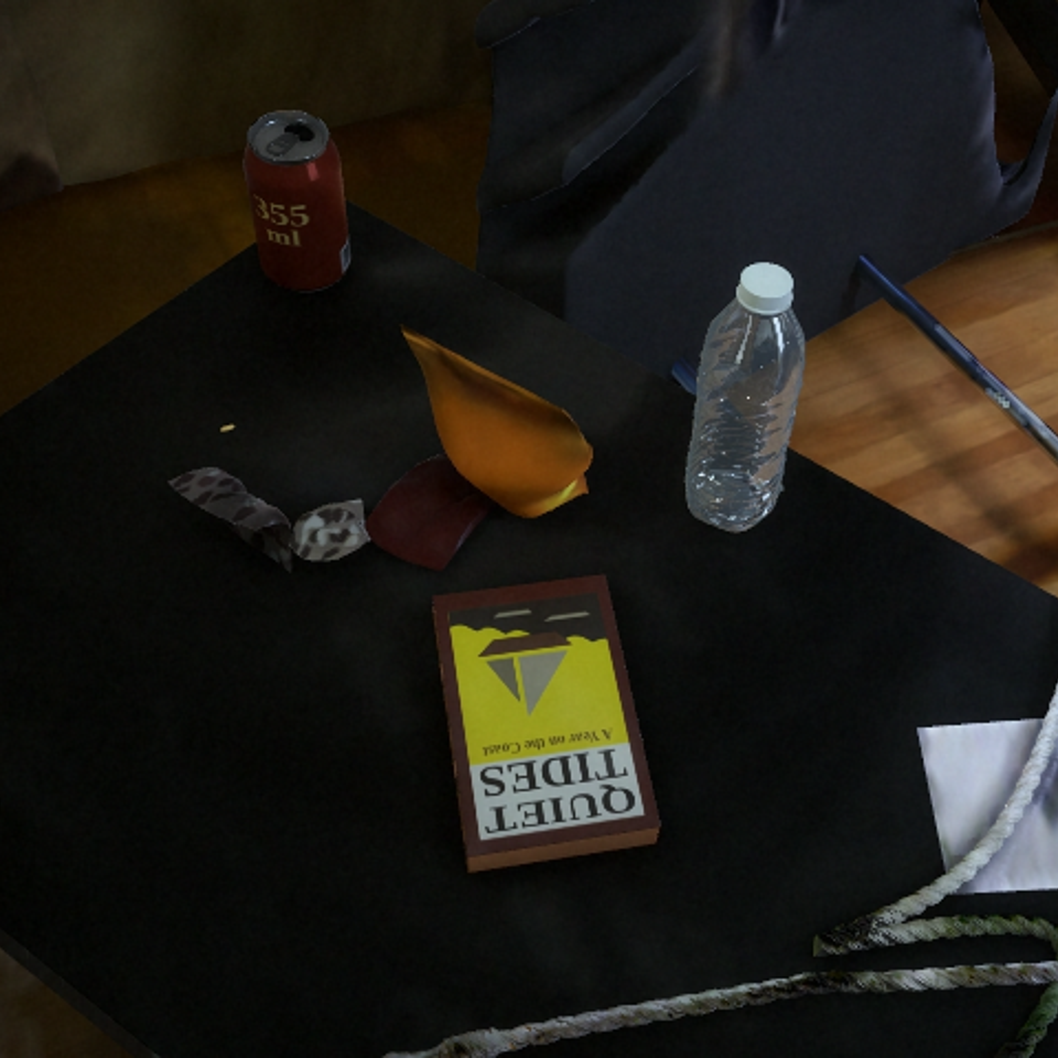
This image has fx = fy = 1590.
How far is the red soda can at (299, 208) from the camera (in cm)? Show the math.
Physical span ~ 12.7 cm
Edges: (282, 110), (313, 290)
Span in the image = sqrt((313 - 282)**2 + (290 - 110)**2) = 183 px
Depth = focal length * physical span / span in the image = 1590 * 12.7 / 183 = 110.3 cm
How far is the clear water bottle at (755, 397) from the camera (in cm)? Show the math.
Physical span ~ 6.2 cm
Edges: (697, 388), (797, 405)
Span in the image = sqrt((797 - 697)**2 + (405 - 388)**2) = 101 px
Depth = focal length * physical span / span in the image = 1590 * 6.2 / 101 = 97.6 cm
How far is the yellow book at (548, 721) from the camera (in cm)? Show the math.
Physical span ~ 10.7 cm
Edges: (449, 734), (634, 710)
Span in the image = sqrt((634 - 449)**2 + (734 - 710)**2) = 187 px
Depth = focal length * physical span / span in the image = 1590 * 10.7 / 187 = 91.0 cm
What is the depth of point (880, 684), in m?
0.972
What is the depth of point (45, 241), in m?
1.780
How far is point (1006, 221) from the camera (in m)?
1.906
